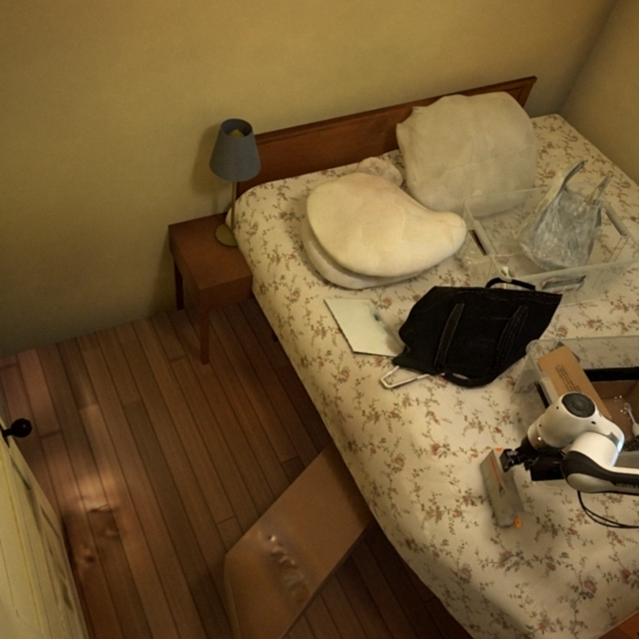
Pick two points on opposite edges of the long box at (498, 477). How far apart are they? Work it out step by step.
Real size ≈ 19.7 cm
Endpoints: (490, 451), (512, 522)
Size in the image = √((512 - 490)² + (522 - 451)²) = 74 px
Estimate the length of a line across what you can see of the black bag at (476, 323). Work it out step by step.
Real size ≈ 37.9 cm
Endpoints: (457, 385), (491, 279)
Size in the image = √((491 - 457)² + (385 - 279)²) = 111 px
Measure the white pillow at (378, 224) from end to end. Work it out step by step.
Real size ≈ 48.6 cm
Endpoints: (324, 182), (433, 266)
Size in the image = √((433 - 324)² + (266 - 182)²) = 138 px
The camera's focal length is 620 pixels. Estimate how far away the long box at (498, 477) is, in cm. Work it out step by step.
Depth = focal length × real size / size in the image = 620 × 19.7 / 74 = 165.1 cm
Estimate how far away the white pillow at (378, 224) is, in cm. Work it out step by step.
Depth = focal length × real size / size in the image = 620 × 48.6 / 138 = 218.3 cm
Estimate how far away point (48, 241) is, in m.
2.284
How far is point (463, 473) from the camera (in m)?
1.824
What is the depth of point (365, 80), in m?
2.393
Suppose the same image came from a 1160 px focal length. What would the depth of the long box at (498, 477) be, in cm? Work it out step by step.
Depth = focal length × real size / size in the image = 1160 × 19.7 / 74 = 308.8 cm
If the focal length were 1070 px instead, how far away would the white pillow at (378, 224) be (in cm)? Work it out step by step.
Depth = focal length × real size / size in the image = 1070 × 48.6 / 138 = 376.8 cm
